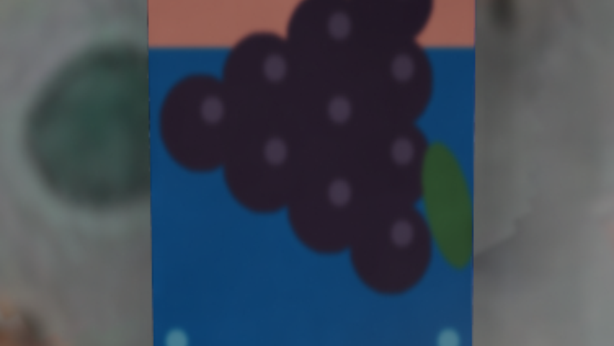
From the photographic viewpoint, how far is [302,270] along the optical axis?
15.3 centimetres

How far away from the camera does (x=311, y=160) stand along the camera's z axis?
0.15m

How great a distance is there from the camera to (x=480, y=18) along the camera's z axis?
21.5cm

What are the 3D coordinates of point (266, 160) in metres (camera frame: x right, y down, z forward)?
(-0.006, -0.002, 0.152)

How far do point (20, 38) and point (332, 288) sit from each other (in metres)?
0.10

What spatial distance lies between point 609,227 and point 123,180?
0.10 meters

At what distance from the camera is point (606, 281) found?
0.22 m

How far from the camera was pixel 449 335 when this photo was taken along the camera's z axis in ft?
0.50

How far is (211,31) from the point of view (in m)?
0.15

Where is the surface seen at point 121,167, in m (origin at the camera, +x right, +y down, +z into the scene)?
(-0.038, -0.001, 0.219)

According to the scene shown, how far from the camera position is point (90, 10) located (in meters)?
0.22

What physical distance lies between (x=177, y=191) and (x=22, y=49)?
81 mm

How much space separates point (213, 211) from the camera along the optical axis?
15.3cm

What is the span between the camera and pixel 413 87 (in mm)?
150

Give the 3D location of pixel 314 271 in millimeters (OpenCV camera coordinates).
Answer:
(1, 14, 153)
